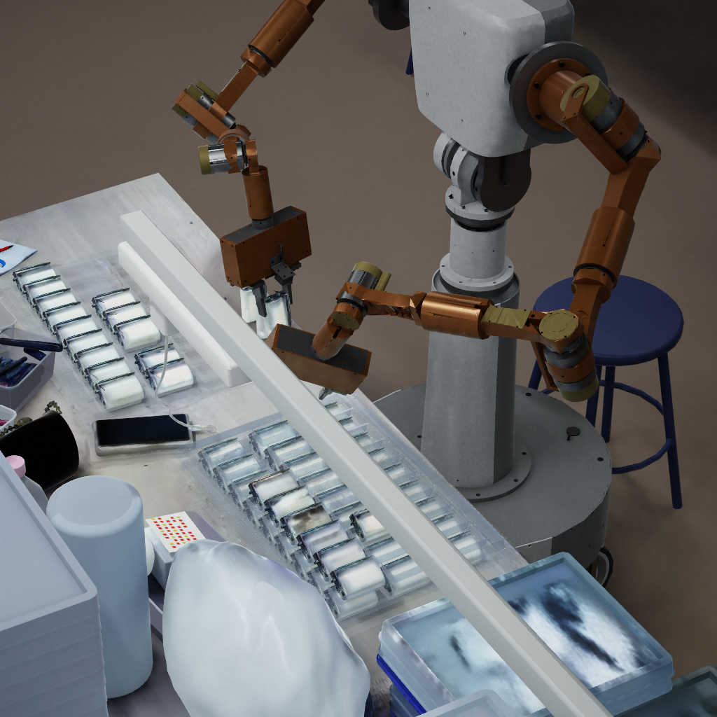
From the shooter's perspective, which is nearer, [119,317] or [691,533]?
[119,317]

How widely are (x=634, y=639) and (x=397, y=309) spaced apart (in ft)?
1.994

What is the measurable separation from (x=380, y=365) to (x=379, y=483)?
2804mm

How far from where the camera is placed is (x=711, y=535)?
14.368ft

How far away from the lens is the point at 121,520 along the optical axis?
108.94 inches

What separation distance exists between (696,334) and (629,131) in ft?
6.394

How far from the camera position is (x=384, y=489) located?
6.777 feet

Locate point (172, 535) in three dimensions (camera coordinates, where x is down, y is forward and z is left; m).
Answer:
(0.261, 3.029, 0.274)

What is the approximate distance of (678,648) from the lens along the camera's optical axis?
409.5 centimetres

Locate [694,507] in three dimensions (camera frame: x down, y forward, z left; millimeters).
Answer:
(324, 4453, -727)

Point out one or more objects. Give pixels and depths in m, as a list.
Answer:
- black phone (127, 433): 3.401 m
- white rounded block (124, 328): 3.623 m

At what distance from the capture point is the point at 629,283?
14.144 ft

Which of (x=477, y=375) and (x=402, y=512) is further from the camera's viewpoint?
(x=477, y=375)

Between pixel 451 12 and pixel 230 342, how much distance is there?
4.192 feet

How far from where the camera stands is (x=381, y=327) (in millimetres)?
5004

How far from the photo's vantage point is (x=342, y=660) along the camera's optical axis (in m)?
2.719

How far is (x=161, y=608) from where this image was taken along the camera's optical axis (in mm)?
3017

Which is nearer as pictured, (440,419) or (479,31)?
(479,31)
